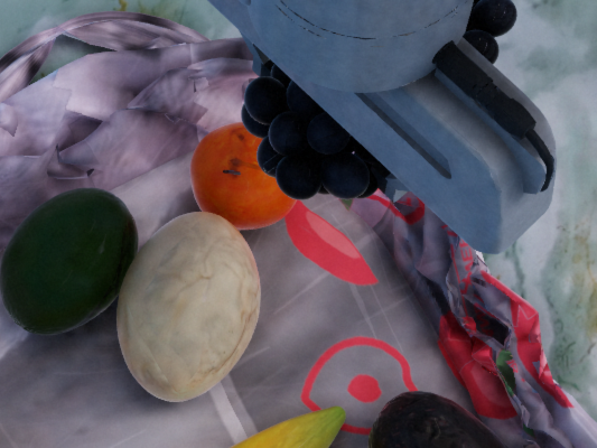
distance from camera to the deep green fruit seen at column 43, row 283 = 1.29 m
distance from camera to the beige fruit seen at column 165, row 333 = 1.27 m
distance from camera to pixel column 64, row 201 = 1.30 m
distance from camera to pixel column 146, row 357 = 1.28 m
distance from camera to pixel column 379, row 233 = 1.36 m
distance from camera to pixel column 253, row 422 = 1.32 m
